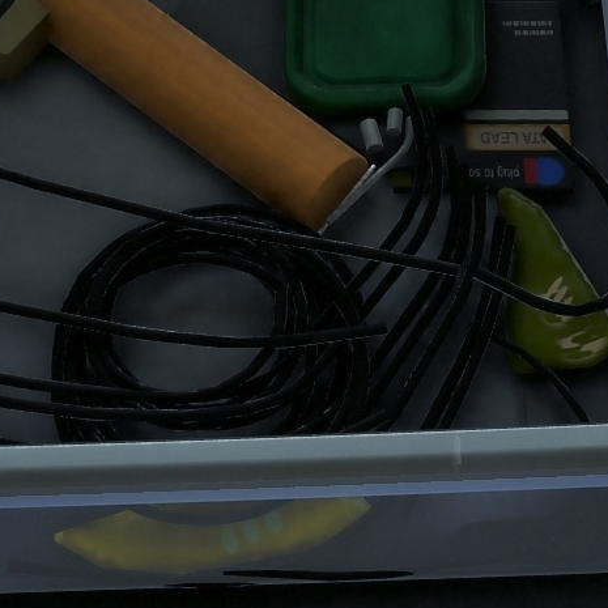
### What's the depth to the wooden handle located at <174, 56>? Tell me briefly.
It's 111 cm away.

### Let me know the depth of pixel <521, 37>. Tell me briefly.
Around 114 cm.

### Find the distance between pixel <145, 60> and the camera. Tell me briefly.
111 cm or so.

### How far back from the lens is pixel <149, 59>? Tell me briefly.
It's roughly 111 cm from the lens.

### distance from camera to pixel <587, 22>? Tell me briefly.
I'd estimate 115 cm.

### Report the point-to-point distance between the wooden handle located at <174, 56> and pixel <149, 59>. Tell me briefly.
I'd say 1 cm.

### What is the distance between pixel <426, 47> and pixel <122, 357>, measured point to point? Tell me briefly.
About 19 cm apart.

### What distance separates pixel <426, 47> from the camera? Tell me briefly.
Looks like 112 cm.

